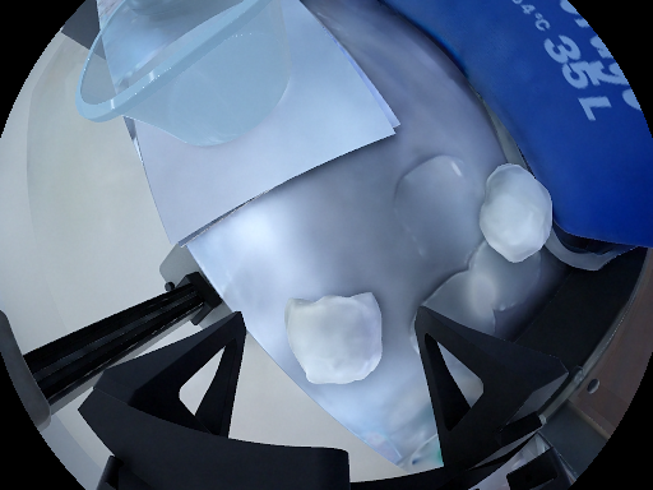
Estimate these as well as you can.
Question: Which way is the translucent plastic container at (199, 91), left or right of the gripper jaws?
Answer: Left.

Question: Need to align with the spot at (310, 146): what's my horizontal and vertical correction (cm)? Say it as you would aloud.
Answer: Left by two centimetres; up by eight centimetres.

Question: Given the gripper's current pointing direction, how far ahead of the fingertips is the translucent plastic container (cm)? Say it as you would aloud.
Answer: Four centimetres.

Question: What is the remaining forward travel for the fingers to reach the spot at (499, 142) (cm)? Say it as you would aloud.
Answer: Thirteen centimetres.

